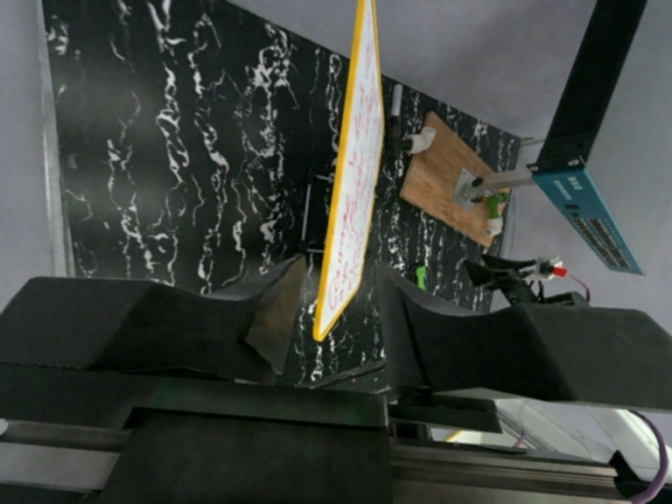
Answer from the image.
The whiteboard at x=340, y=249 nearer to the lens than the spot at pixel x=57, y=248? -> Yes
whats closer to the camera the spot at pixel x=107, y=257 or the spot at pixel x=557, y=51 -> The spot at pixel x=107, y=257
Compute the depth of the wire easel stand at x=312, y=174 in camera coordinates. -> 38.9cm
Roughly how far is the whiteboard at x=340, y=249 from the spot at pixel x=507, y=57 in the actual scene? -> 51.7cm
